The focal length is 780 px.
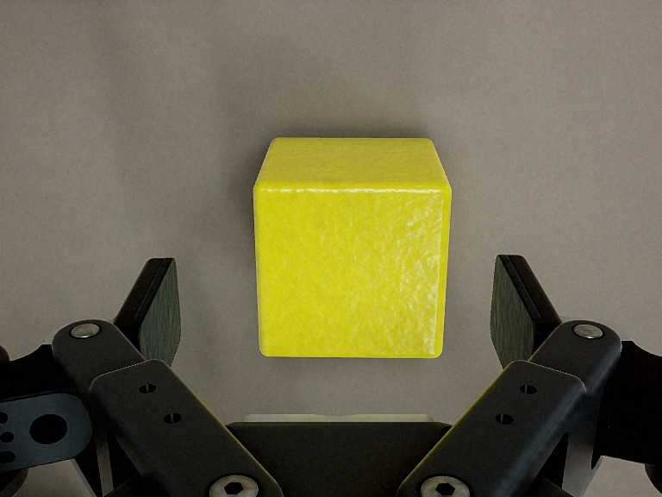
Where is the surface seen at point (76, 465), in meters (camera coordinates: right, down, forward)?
(-0.046, 0.039, 0.141)

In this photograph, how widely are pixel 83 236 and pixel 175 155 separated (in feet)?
0.14

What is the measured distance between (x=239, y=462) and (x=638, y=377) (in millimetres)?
74

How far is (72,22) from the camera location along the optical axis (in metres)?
0.22

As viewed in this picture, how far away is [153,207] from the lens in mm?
243

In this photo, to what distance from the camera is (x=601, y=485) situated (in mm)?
279

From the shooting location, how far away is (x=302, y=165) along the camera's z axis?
20.3 cm

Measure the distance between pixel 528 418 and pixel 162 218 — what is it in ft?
0.53

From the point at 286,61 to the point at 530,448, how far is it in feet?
0.50

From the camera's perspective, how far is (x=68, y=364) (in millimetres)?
129

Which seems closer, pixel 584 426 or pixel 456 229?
pixel 584 426

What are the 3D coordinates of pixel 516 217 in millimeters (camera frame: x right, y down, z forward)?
(58, -10, 242)

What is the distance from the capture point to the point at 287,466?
0.11m

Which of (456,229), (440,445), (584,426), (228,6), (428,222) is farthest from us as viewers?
(456,229)

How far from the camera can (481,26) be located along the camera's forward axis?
22.1 cm

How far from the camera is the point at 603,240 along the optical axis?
9.60 inches

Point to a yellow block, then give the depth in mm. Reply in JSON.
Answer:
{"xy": [369, 204], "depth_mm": 190}

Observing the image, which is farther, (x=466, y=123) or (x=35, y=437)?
(x=466, y=123)
